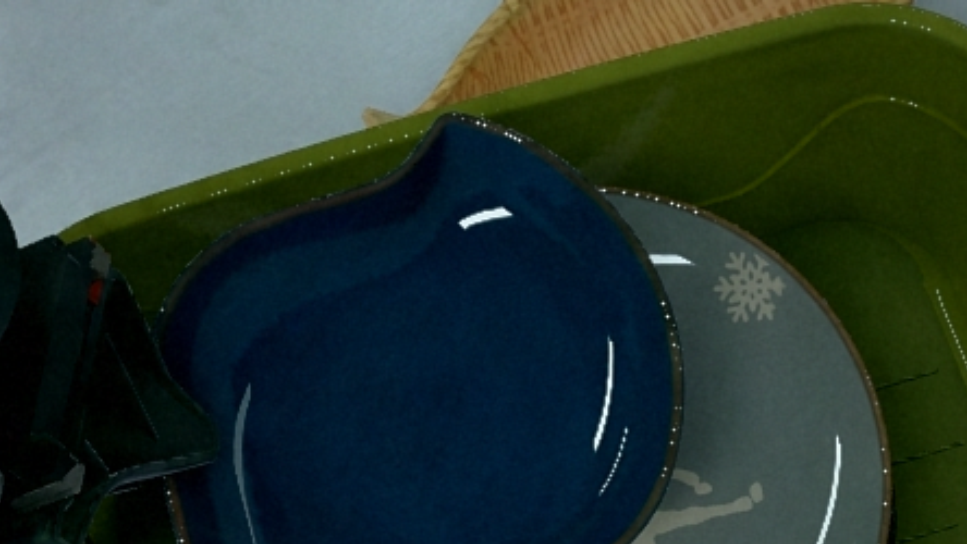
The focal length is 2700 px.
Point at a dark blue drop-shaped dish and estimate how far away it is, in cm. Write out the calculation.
Position in the image: (386, 514)
Edges: (175, 535), (657, 271)
Size in pixels = sqrt((657 - 175)**2 + (535 - 271)**2) = 550 px
True size ~ 17.5 cm
Distance = focal length * true size / size in pixels = 2700 * 17.5 / 550 = 85.9 cm
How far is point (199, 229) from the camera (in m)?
0.928
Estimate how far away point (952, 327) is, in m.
1.078
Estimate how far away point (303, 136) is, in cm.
110.3
